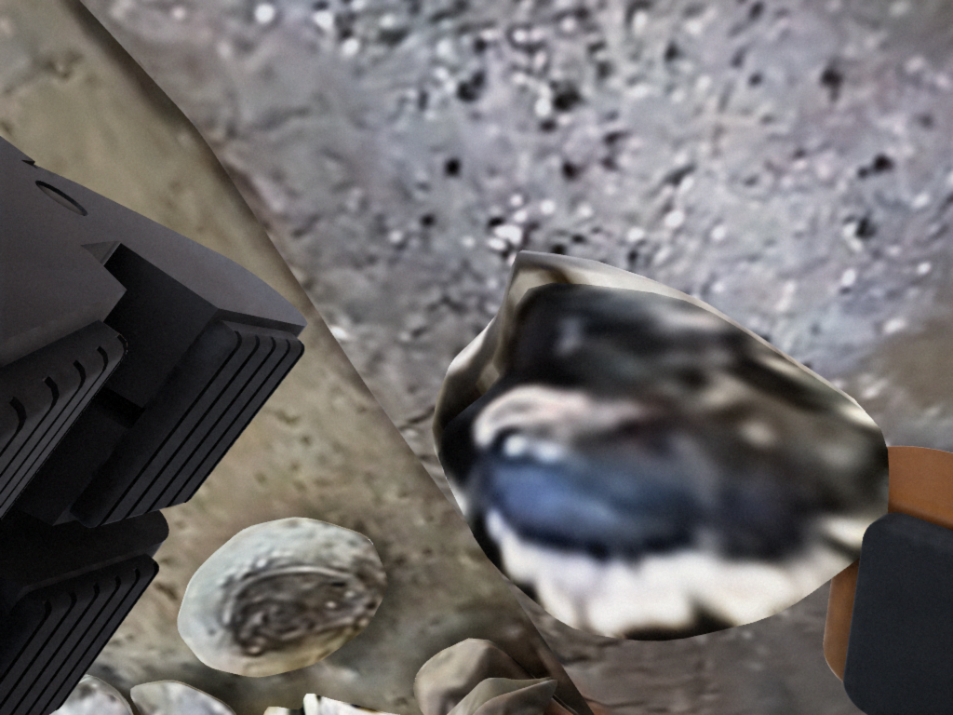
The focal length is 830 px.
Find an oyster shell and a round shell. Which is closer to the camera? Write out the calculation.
Oyster shell: pixel (571, 413), depth: about 8.8 cm
Round shell: pixel (266, 571), depth: about 18.8 cm
Comparison: 8.8 < 18.8
Answer: oyster shell
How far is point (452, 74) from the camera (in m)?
0.133
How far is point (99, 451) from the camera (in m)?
0.068
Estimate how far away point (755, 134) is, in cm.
13.0
